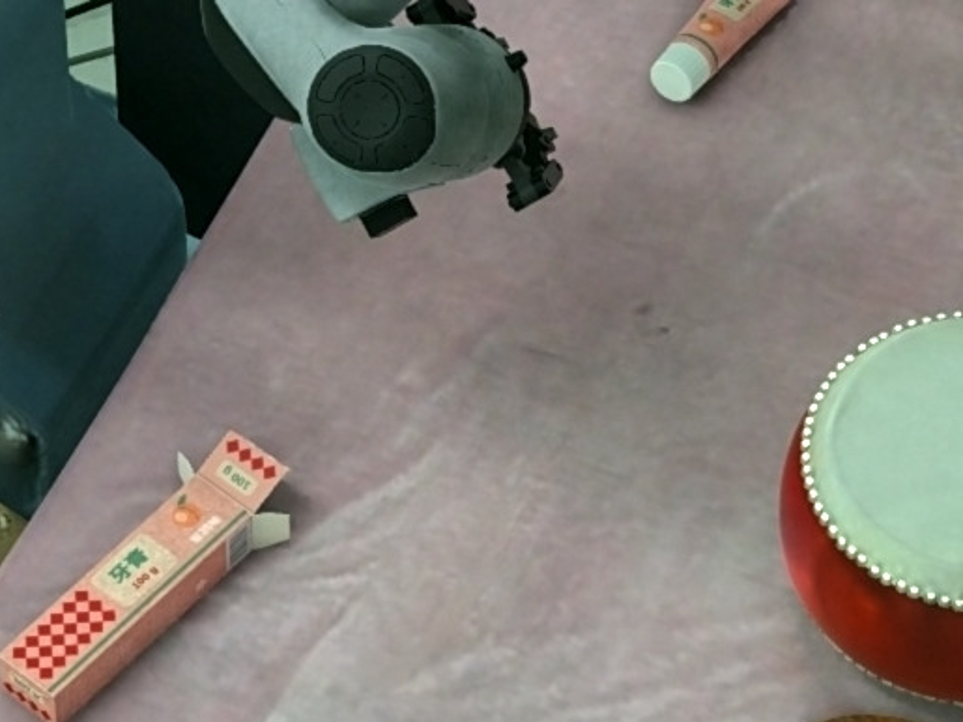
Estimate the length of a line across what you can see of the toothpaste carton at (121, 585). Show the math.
True size ~ 22.1 cm
Opposite edges: (0, 686), (275, 460)
Size in pixels = sqrt((275 - 0)**2 + (686 - 460)**2) = 356 px
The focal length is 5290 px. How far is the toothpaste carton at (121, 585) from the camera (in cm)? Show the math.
Distance = focal length * true size / size in pixels = 5290 * 22.1 / 356 = 328.4 cm
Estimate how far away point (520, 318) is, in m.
3.34
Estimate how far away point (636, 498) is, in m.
3.26
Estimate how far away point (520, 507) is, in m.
3.26
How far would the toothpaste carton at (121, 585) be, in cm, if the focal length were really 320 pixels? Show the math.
Distance = focal length * true size / size in pixels = 320 * 22.1 / 356 = 19.9 cm
